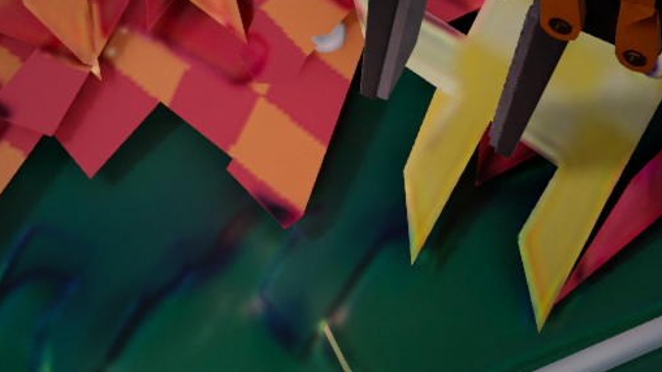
the depth at pixel column 403, row 50 in mm? 653
What's the straight distance from the paper craft at column 65, row 9 over to pixel column 418, row 168 in mm? 115
Compute the depth of the paper craft at column 65, row 9 in camera coordinates. Measure in mm. 737
